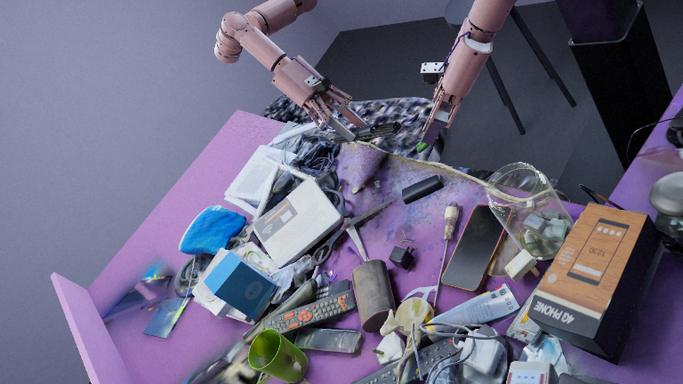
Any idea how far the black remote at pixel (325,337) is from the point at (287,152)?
19.7 inches

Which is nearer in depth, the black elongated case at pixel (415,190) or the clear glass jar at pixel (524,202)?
the clear glass jar

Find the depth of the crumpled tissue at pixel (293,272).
44.0 inches

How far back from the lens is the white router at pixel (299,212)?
46.3 inches

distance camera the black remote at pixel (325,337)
39.0 inches

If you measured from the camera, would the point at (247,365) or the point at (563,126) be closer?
the point at (247,365)

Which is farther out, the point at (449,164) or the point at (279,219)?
the point at (449,164)

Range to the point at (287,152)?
51.9 inches

